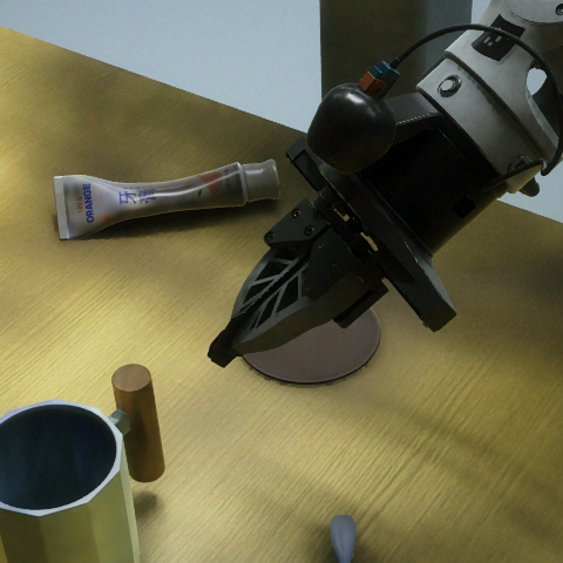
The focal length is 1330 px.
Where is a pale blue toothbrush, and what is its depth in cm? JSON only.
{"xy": [345, 555], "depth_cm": 76.0}
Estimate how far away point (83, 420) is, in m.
0.743
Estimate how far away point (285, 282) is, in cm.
68.7
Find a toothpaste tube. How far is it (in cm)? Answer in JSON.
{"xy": [212, 189], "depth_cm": 100.9}
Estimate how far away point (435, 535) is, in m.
0.787
